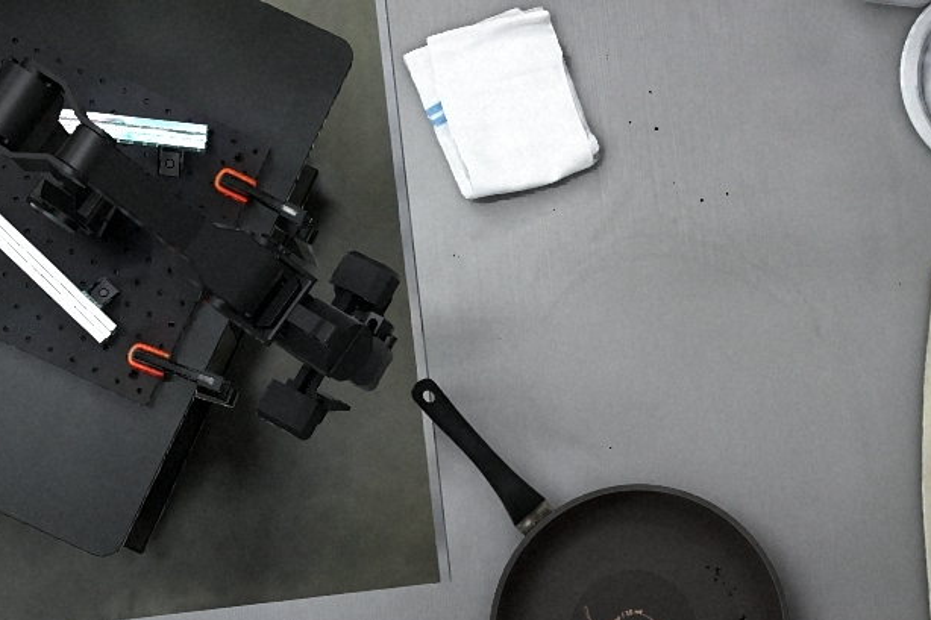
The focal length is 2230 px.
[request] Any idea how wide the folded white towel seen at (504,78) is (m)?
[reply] 0.16
